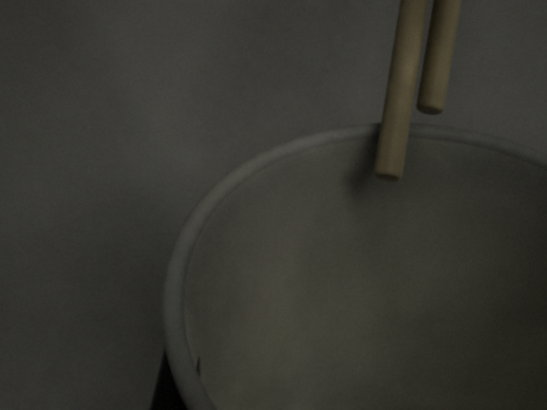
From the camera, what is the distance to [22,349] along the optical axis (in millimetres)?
266

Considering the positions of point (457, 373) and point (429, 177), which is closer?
point (429, 177)

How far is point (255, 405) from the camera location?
0.20 metres

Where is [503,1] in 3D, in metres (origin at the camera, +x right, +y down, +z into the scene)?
(0.065, -0.058, 0.241)

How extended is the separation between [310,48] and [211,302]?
4.37 inches

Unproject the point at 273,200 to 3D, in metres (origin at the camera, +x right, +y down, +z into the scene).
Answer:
(0.000, -0.001, 0.164)

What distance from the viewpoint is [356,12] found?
0.795ft

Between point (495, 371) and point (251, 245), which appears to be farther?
point (495, 371)

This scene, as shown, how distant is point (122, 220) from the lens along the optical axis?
257 mm

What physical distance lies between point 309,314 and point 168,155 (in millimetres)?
83

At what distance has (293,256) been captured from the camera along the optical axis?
6.98 inches

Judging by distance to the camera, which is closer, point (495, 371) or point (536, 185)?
point (536, 185)

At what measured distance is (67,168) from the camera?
254 mm

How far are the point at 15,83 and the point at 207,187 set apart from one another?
0.07m

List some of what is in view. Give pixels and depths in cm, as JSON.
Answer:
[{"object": "wooden chopstick", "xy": [429, 86], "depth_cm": 16.4}]

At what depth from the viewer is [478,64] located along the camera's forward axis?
0.24 meters

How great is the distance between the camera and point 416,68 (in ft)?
0.54

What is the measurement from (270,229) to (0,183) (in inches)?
4.77
